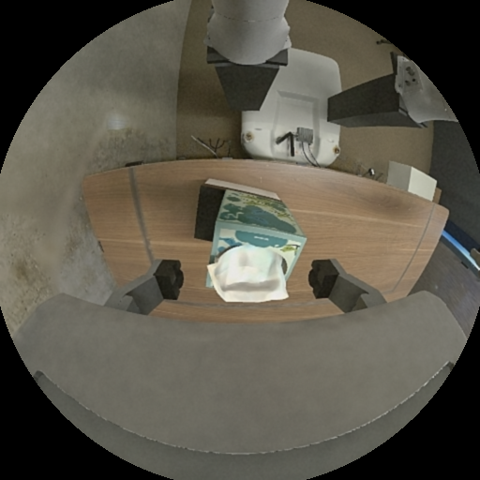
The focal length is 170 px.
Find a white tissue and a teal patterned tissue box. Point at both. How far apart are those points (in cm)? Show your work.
White tissue: at (228, 277), depth: about 19.0 cm
Teal patterned tissue box: at (240, 218), depth: about 20.3 cm
Difference across the image: about 6.8 cm
Depth difference = 20.3 - 19.0 = 1.3 cm
Distance = sqrt(difference across the image^2 + depth difference^2) = sqrt(6.8^2 + 1.3^2) = 6.9 cm
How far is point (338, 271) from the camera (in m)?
0.08
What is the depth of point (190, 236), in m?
0.44
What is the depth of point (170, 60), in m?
0.59
